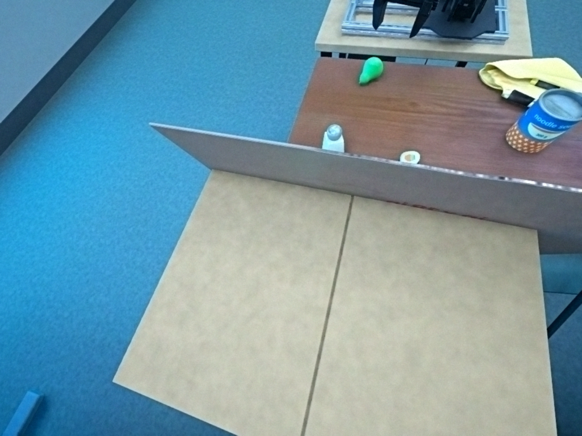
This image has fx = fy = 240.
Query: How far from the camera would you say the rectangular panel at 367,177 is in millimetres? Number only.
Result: 329
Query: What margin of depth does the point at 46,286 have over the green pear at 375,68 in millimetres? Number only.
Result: 675
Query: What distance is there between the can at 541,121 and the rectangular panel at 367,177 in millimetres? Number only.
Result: 301
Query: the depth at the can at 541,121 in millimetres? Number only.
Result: 374
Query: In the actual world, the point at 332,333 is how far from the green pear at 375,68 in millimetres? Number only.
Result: 515
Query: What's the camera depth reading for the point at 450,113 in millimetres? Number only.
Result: 478
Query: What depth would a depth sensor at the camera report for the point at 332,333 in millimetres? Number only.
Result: 346
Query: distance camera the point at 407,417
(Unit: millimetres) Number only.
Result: 300
